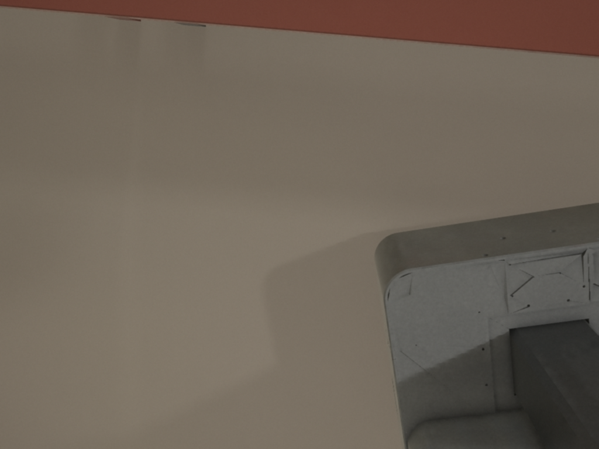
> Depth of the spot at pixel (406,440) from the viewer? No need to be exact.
37 inches.
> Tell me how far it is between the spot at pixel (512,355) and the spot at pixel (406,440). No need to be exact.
9 inches.
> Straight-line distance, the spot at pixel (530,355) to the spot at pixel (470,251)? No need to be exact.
7 inches.
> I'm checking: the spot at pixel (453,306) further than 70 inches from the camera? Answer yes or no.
No.
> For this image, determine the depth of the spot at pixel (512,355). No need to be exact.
34 inches.
